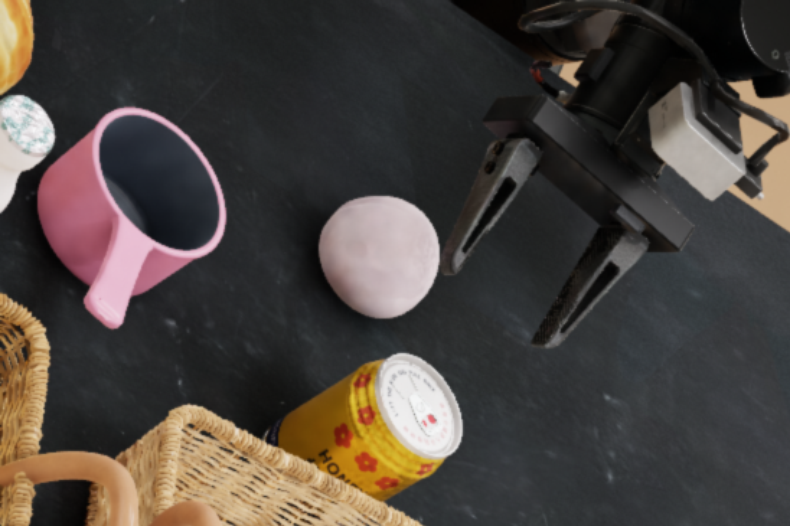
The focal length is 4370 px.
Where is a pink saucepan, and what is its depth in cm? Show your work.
Location: (154, 189)
Edge pixels: (74, 145), (177, 270)
Size in the image = sqrt((177 - 74)^2 + (270 - 145)^2) = 162 px
True size: about 8.0 cm
Distance = focal length * true size / size in the image = 4370 * 8.0 / 162 = 215.8 cm
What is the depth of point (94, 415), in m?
2.13
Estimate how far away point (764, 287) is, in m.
2.60
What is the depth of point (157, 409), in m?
2.16
